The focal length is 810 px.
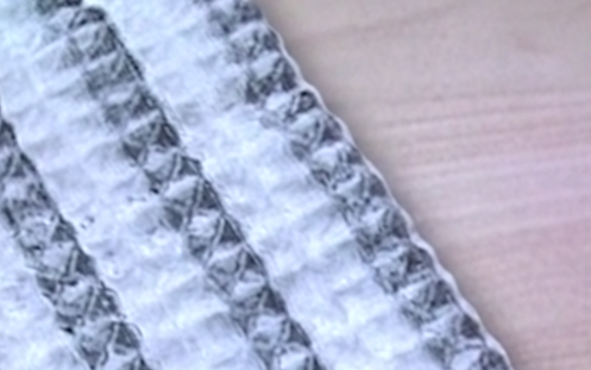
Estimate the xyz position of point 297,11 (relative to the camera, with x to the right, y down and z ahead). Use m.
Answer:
(0.000, -0.048, 0.228)

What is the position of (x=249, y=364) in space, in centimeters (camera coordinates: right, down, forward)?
(-1.1, 4.3, 19.0)

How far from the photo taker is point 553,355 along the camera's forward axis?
201 mm

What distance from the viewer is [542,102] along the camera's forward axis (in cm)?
22.4

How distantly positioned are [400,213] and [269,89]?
0.154 ft

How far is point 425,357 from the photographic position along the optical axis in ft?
0.633

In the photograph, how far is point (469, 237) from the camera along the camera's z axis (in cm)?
21.0

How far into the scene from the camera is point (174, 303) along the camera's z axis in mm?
192

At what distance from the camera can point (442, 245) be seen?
208 mm

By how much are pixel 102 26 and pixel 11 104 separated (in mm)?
31

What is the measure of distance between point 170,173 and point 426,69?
0.076 metres

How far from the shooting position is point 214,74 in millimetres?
211

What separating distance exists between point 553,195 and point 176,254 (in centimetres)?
9.9

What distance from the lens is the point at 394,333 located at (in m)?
0.194

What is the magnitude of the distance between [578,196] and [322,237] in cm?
7.0

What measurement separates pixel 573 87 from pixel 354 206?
0.073m

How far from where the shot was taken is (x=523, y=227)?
212mm

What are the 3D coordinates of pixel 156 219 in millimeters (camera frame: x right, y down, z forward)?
(-35, 9, 199)
